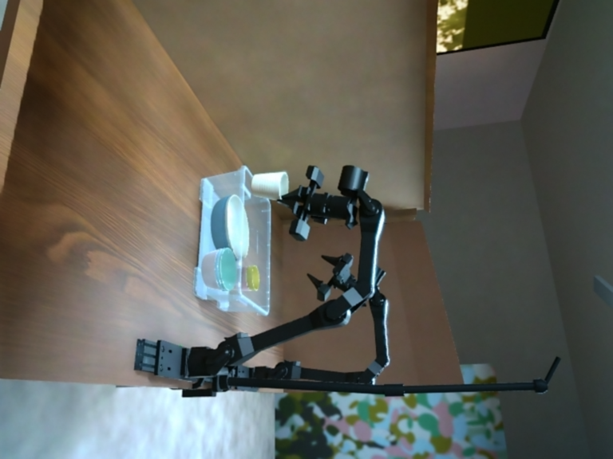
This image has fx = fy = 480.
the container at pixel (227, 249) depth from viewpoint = 1.30 m
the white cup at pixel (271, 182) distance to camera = 1.22 m
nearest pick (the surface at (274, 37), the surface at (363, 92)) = the surface at (274, 37)
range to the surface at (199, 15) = 1.15 m
